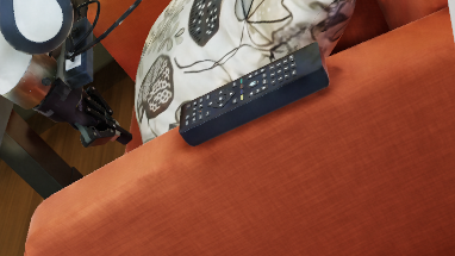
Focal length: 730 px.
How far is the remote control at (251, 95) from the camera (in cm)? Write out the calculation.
Physical span ≈ 16.4 cm
Opposite edges: (178, 130), (326, 61)
Span in the image = √((326 − 178)² + (130 − 61)²) = 163 px
Distance from the camera = focal length × physical span / span in the image = 730 × 16.4 / 163 = 73.4 cm
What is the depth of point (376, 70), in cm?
70.0
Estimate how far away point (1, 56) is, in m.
1.027
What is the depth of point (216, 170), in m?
0.780
